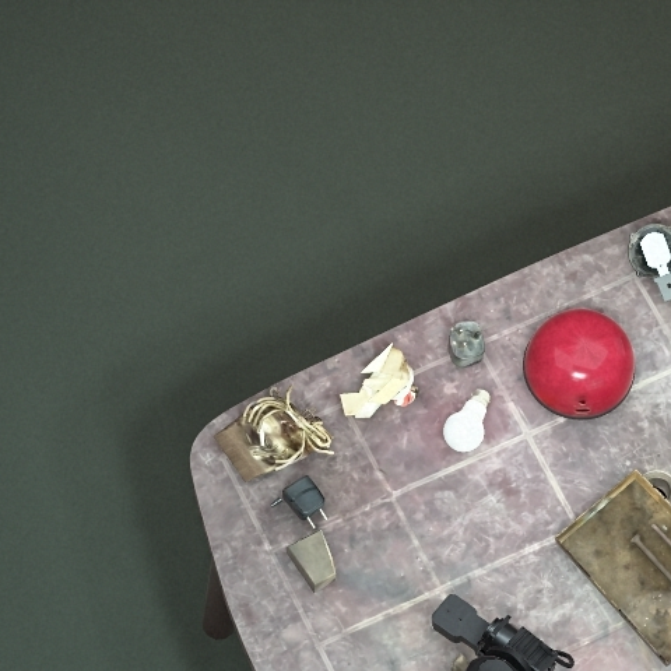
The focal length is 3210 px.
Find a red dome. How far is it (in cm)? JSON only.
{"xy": [578, 357], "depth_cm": 449.8}
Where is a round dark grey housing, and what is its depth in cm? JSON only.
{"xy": [645, 253], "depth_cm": 461.8}
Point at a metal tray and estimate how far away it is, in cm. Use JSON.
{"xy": [612, 545], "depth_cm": 447.4}
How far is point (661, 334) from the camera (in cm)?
461.0
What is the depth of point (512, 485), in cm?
450.7
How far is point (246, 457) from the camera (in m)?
4.484
